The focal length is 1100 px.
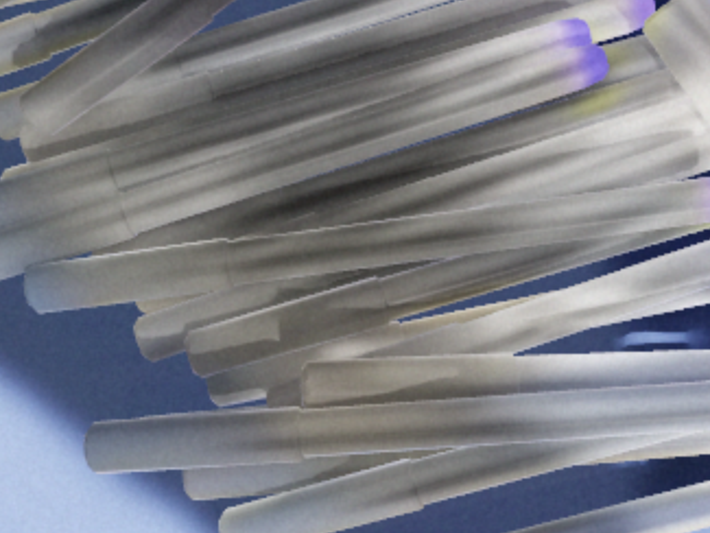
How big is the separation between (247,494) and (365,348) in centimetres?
4.0

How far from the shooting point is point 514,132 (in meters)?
0.232

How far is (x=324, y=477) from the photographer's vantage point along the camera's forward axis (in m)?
0.226

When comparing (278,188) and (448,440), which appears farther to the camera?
(278,188)

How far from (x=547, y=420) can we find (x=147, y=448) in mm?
76

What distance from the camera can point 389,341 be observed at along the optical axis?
0.227 meters

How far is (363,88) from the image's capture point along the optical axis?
0.227 meters

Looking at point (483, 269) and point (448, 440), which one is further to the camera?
point (483, 269)

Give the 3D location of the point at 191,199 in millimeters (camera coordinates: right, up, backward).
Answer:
(-33, 13, -224)

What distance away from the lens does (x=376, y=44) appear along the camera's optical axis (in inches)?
9.25

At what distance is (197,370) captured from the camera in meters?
0.224

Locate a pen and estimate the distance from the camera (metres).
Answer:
[123,119], 0.234 metres

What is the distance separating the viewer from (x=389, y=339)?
22.7 centimetres

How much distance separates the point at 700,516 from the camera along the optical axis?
0.223 metres

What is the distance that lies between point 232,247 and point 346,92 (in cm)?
3.9

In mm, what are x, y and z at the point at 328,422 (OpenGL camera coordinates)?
(-5, -29, -206)

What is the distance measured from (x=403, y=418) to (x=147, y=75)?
92 millimetres
